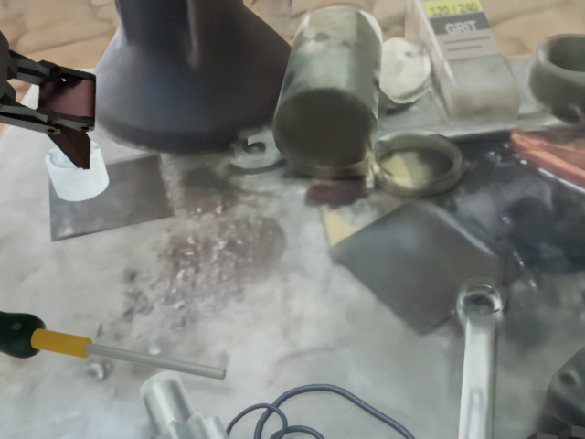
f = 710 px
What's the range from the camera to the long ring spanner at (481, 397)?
Approx. 13.9 inches

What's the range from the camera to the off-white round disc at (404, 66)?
Approx. 23.2 inches

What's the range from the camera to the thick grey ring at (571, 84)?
Approx. 21.2 inches

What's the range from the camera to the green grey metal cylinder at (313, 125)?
Approx. 19.1 inches

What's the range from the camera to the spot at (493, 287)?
Approx. 16.2 inches

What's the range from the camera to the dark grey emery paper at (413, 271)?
Approx. 16.9 inches

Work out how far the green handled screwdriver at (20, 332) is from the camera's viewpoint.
Approx. 15.2 inches

